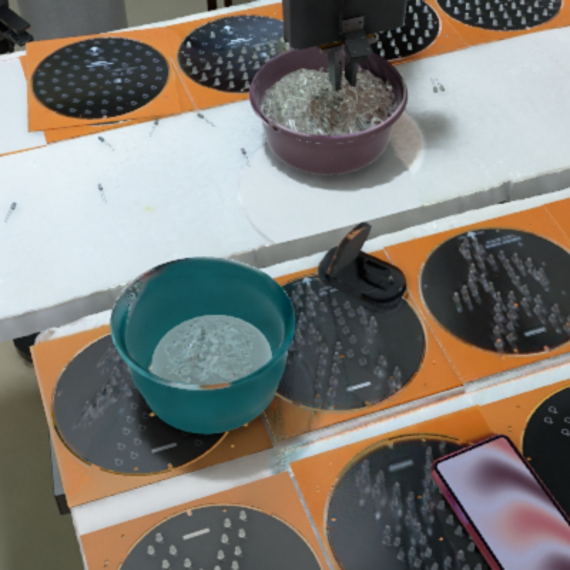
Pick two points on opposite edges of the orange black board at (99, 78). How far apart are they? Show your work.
True span: about 20.0 cm
Edges: (27, 87), (172, 69)
Span in the image = sqrt((172 - 27)^2 + (87 - 69)^2) = 146 px
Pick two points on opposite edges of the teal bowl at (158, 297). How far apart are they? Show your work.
True span: about 18.0 cm
Edges: (169, 261), (253, 418)
Span in the image = sqrt((253 - 169)^2 + (418 - 261)^2) = 178 px
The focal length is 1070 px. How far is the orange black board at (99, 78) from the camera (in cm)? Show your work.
Distance from the camera = focal length * true span / span in the image = 1070 * 20.0 / 146 = 146.6 cm
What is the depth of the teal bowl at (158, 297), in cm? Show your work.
Distance from the camera = focal length * true span / span in the image = 1070 * 18.0 / 178 = 108.2 cm
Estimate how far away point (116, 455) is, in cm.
103.6
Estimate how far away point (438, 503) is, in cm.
99.1
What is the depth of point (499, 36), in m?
1.54
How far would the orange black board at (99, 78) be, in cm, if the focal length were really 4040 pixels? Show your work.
Distance from the camera = focal length * true span / span in the image = 4040 * 20.0 / 146 = 553.4 cm
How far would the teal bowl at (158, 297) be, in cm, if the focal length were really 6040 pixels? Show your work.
Distance from the camera = focal length * true span / span in the image = 6040 * 18.0 / 178 = 610.8 cm
